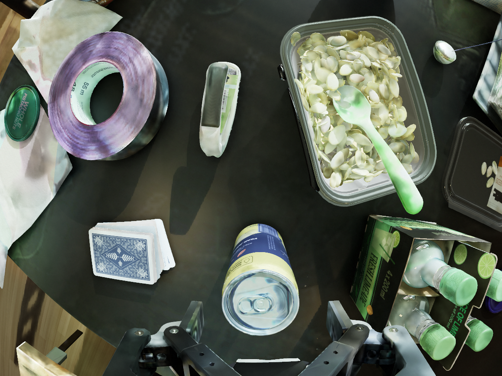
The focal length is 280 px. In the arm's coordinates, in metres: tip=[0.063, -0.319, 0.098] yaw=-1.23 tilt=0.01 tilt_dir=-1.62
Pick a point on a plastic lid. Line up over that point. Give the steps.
Plastic lid: at (476, 140)
Spot straight below the gripper: (262, 251)
Offset right in the image ~ 0.310 m
Offset up in the image ~ 0.138 m
Image right, in the arm's axes = (cos(yaw), sin(yaw)) = (cos(-1.23), sin(-1.23)) = (0.334, -0.942)
Image up, in the arm's axes = (-sin(yaw), cos(yaw)) = (0.942, 0.334)
Move = offset right * image right + offset up * image up = 0.310 * (0.334, -0.942) + 0.138 * (0.942, 0.334) = (0.234, -0.246) m
Goal = tip + move = (0.063, -0.319) + (0.234, -0.246) = (0.297, -0.565) m
Distance to move = sqrt(0.234**2 + (-0.246)**2) = 0.340 m
Lined up already (within 0.02 m)? 0.340 >= 0.02, so no
